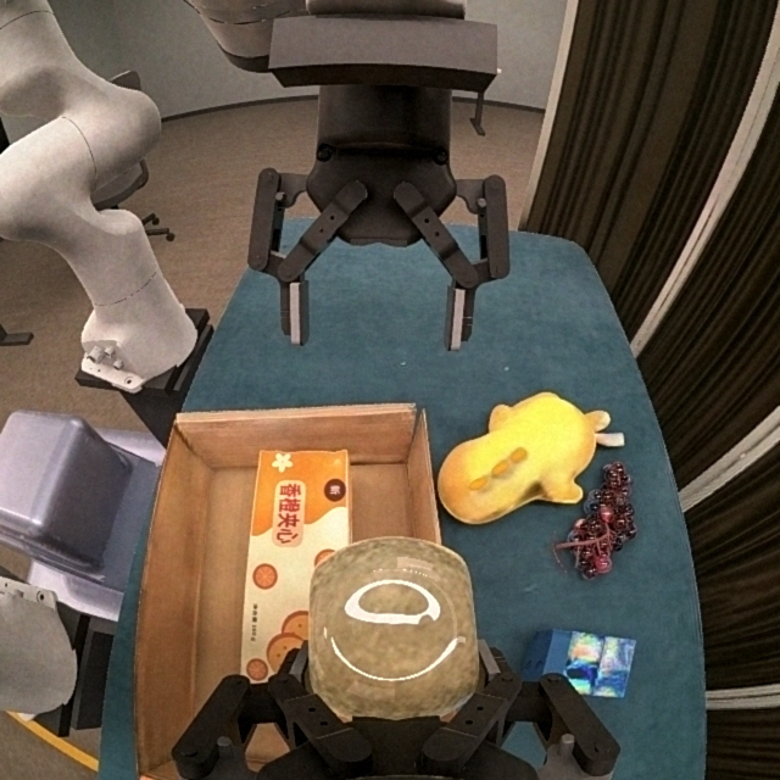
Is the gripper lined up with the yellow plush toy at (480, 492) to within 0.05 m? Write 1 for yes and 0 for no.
0
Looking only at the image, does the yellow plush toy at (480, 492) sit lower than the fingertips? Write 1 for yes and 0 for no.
0
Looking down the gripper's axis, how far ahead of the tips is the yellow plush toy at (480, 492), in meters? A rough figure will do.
~0.20 m
